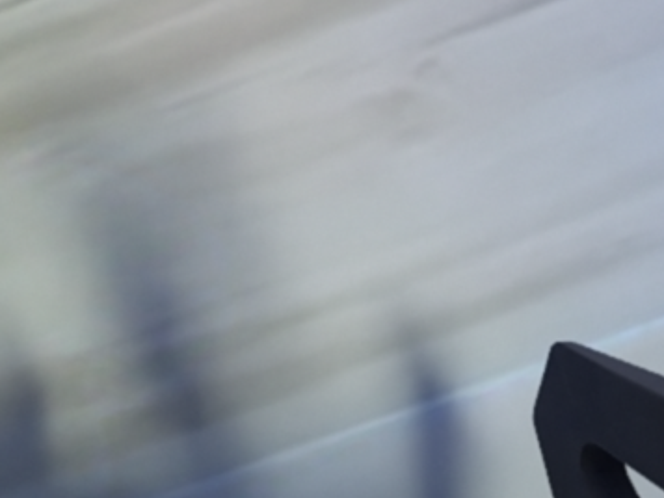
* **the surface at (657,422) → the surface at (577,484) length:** 0.020 metres
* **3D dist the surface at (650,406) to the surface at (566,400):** 0.019 metres
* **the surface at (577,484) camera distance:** 0.092 metres
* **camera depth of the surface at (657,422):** 0.076 metres
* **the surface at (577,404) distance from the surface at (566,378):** 0.004 metres
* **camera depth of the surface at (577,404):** 0.093 metres
